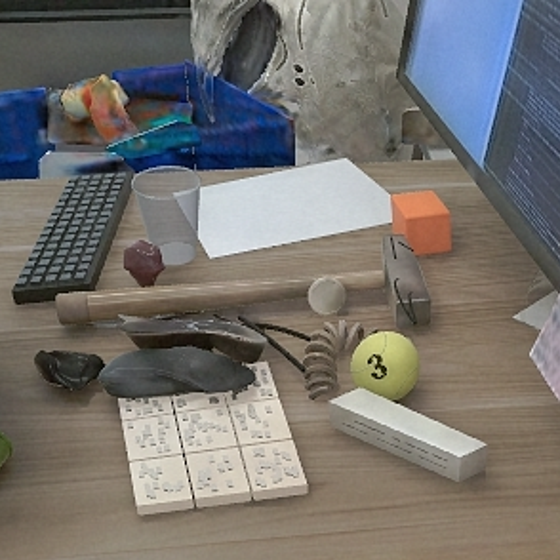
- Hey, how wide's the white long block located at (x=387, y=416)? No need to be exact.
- About 4 centimeters across.
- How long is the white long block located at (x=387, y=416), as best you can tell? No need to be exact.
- Maybe 15 centimeters.
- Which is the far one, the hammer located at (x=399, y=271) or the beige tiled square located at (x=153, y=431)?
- That would be the hammer.
